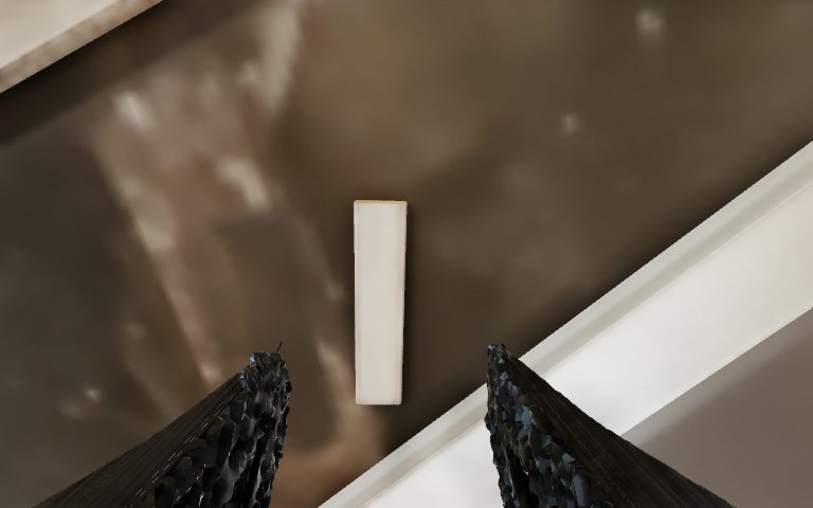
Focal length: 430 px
Measured against the claw, the spot at (771,267) lies right.
Measured against the claw, the spot at (632,288) lies right.
Along the tool axis, the pale offcut sits beyond the tool tip by 2.1 inches.
For the fingertips to be even with the spot at (771,267), the arm must advance 1.8 inches.
